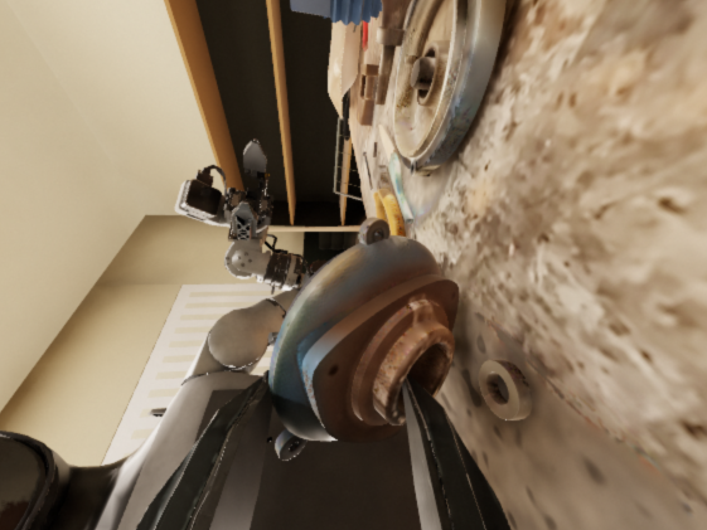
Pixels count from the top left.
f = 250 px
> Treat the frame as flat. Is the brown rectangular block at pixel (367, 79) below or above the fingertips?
In the frame, the brown rectangular block at pixel (367, 79) is above the fingertips.
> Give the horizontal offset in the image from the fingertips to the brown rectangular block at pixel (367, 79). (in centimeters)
I'd say 2.8 cm right.
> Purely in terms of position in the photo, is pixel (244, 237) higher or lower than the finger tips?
In the photo, pixel (244, 237) appears higher than the finger tips.
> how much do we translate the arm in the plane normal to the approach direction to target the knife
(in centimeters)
It needs 4.8 cm right and 6.3 cm up.
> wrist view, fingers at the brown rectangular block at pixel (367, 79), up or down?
Needs to go up.
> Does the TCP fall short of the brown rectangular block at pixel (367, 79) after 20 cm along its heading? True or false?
true
